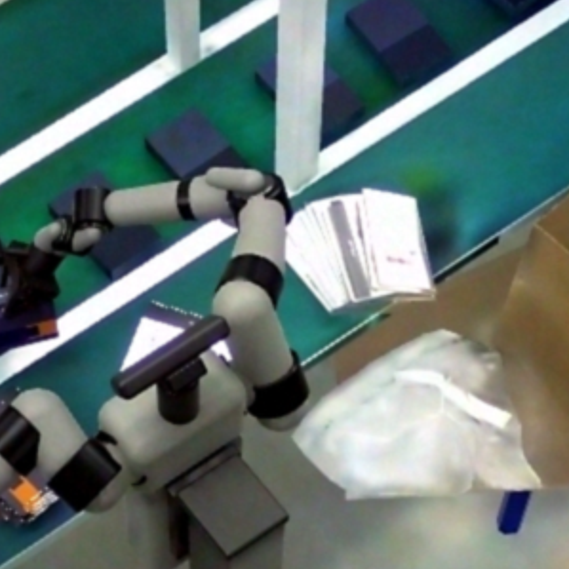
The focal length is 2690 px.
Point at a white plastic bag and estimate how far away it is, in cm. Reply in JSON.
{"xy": [442, 444], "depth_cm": 464.3}
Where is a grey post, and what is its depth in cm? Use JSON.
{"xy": [187, 18], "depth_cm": 453.3}
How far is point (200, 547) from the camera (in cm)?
387.4
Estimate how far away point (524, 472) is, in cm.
469.2
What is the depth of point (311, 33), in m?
4.168
